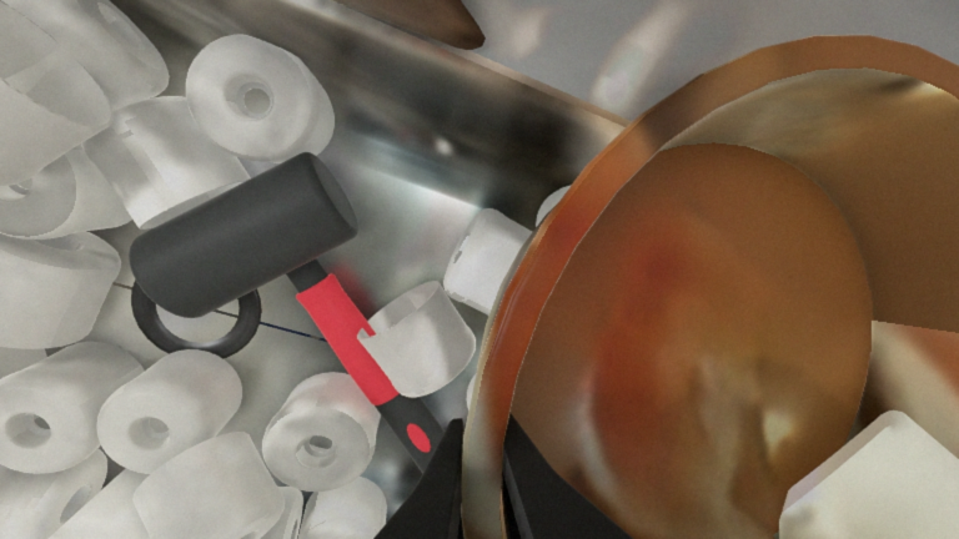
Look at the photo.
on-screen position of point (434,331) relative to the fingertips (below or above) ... above
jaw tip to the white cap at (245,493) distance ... 18 cm
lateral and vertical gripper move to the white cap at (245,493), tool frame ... 12 cm left; 11 cm down
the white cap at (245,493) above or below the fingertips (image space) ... below
